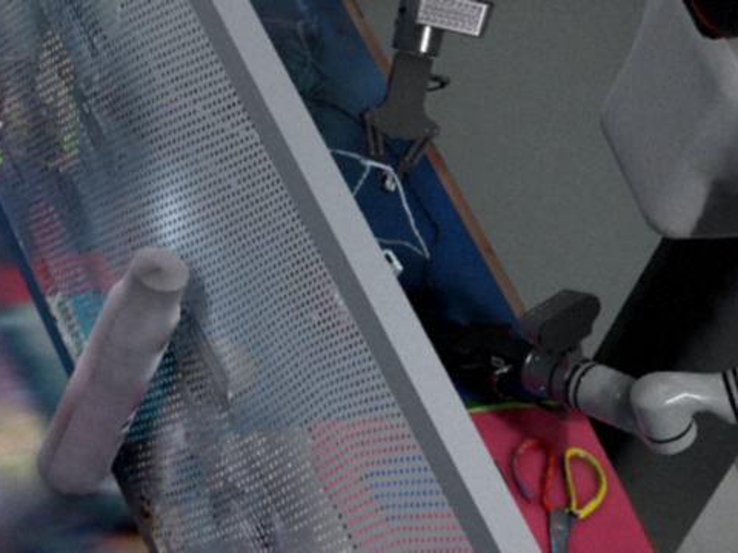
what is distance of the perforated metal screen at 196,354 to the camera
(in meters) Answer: 3.82
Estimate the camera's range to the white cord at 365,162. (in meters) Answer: 4.18
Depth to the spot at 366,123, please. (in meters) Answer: 4.22
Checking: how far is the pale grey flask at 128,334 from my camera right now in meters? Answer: 3.78
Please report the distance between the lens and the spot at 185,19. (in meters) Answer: 3.76
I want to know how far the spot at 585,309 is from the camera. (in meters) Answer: 4.08
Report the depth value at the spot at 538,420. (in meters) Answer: 4.26
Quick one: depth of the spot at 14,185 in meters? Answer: 4.17
